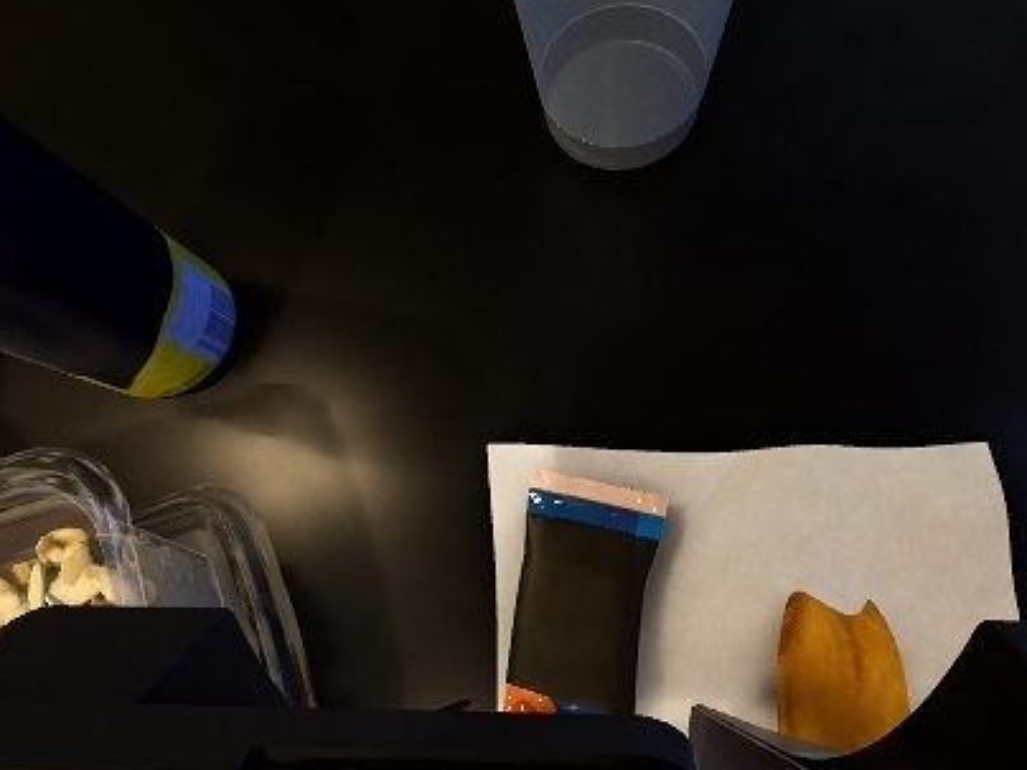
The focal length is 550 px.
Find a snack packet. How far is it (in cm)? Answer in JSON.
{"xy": [585, 659], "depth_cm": 17.0}
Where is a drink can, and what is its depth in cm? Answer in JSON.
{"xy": [85, 301], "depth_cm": 15.2}
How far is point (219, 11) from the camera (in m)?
0.253
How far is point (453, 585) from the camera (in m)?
0.194
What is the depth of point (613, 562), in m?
0.174
